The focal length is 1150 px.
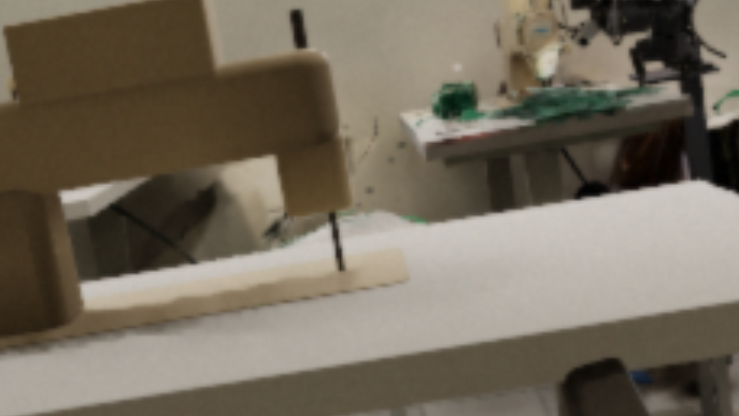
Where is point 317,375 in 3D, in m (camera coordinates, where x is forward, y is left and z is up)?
(0.799, 0.036, -0.117)

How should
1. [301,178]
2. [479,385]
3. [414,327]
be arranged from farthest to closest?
[301,178] → [414,327] → [479,385]

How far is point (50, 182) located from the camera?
1.06 metres

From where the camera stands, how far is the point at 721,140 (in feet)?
10.51

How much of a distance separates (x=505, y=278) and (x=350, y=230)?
1.36 metres

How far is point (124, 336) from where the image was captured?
1.00 metres

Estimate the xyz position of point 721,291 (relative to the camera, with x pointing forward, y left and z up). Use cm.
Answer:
(82.8, -25.0, -6.0)

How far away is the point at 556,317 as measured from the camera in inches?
32.71

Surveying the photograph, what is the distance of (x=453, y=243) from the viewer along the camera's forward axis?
118.9 cm

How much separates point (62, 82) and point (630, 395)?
582mm

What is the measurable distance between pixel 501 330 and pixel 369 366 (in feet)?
0.33

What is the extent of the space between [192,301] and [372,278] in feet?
0.59

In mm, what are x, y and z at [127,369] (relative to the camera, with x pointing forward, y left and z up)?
(885, 189, -126)

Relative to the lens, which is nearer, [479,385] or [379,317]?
[479,385]

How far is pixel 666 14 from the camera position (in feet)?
7.40

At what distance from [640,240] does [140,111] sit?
469mm

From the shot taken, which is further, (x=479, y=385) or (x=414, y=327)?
(x=414, y=327)

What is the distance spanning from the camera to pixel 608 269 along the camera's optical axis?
0.96m

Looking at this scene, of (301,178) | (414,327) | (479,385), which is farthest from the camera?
(301,178)

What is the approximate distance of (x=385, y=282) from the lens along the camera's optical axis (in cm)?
104.2

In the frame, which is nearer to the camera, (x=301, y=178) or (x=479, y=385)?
(x=479, y=385)

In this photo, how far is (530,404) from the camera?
115.13 inches

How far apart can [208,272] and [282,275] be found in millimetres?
137
